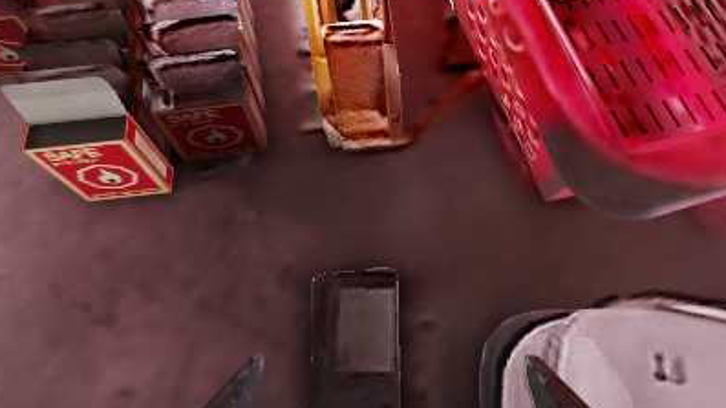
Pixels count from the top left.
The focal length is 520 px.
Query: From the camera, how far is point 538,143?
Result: 318 millimeters
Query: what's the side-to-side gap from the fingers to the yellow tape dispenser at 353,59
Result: 20 millimeters to the left
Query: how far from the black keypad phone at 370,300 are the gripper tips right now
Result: 191 millimeters
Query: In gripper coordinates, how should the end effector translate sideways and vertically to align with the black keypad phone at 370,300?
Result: 11 millimeters to the left, then 90 millimeters down
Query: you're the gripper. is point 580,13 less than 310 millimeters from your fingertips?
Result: no
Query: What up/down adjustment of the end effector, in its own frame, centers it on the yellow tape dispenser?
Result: 54 millimeters up
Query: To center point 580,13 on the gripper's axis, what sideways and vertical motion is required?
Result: 166 millimeters to the right, then 76 millimeters up
